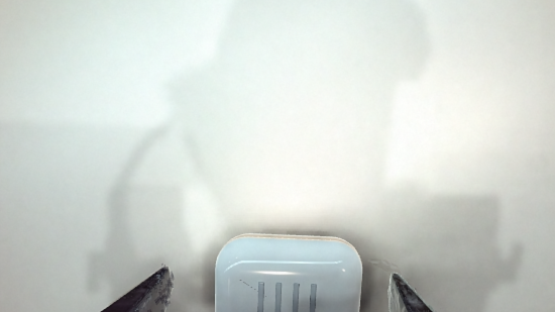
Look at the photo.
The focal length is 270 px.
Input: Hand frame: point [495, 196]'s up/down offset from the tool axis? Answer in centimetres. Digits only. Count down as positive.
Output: -2.5
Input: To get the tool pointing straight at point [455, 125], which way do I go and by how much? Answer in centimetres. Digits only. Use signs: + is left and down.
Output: [-7.1, -5.3]
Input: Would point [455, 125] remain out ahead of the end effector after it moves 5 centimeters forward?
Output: no
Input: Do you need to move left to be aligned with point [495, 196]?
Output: no
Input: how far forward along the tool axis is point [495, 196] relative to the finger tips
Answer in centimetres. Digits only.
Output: 2.2
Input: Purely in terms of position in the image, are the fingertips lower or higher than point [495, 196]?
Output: lower
